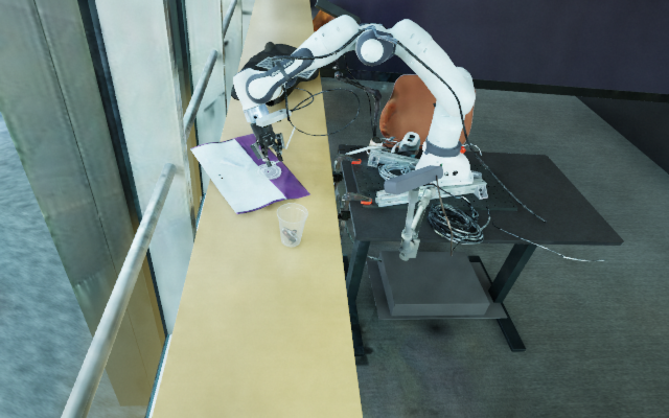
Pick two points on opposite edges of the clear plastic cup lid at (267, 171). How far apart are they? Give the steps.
Real size ≈ 9.9 cm
Edge pixels: (255, 171), (281, 171)
Size in the image = 281 - 255 = 26 px
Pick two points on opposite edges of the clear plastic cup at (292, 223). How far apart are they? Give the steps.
Real size ≈ 13.7 cm
Edge pixels: (292, 202), (292, 246)
Size in the image = 246 - 202 = 44 px
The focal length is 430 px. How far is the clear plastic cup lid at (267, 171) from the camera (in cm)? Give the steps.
Distance from the camera = focal length × real size / size in the image = 430 × 9.9 / 26 = 163.7 cm
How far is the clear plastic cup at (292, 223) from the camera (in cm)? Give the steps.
Distance from the camera = focal length × real size / size in the image = 430 × 13.7 / 44 = 133.9 cm
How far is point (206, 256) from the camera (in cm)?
128.8
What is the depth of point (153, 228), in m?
1.12
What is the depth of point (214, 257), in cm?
128.9
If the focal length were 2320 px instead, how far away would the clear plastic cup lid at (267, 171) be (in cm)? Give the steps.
Distance from the camera = focal length × real size / size in the image = 2320 × 9.9 / 26 = 883.4 cm
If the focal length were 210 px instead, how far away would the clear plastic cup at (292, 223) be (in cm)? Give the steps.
Distance from the camera = focal length × real size / size in the image = 210 × 13.7 / 44 = 65.4 cm
